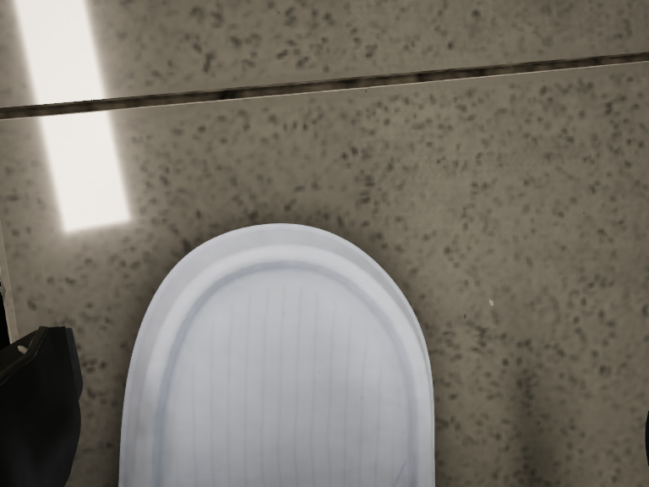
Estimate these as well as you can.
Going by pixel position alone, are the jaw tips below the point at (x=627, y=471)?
No

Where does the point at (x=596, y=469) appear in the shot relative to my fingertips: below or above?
Below

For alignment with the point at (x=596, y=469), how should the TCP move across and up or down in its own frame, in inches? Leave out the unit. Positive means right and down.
[3.2, 3.7]

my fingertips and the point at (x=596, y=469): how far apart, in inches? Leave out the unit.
5.7

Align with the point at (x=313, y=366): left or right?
left

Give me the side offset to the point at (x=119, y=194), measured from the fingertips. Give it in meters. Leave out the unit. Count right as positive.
-0.068

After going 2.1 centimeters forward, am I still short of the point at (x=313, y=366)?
Yes

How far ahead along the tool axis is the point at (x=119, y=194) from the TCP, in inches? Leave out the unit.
2.8

